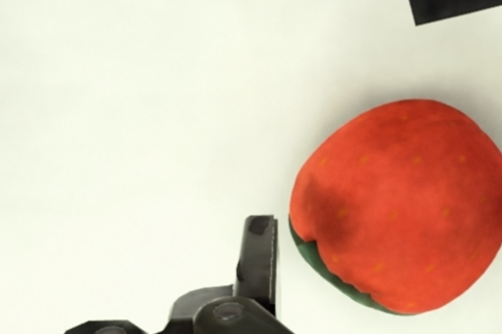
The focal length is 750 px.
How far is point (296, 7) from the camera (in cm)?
19.8
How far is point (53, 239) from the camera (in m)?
0.22
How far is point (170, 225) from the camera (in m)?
0.22
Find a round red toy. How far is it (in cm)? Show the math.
Pixel: (376, 221)
Opposite edges: (329, 282), (481, 130)
Span in pixels = sqrt((481 - 329)^2 + (282 - 130)^2) = 215 px
Physical span: about 5.3 cm
Depth = focal length * physical span / span in pixels = 750 * 5.3 / 215 = 18.5 cm
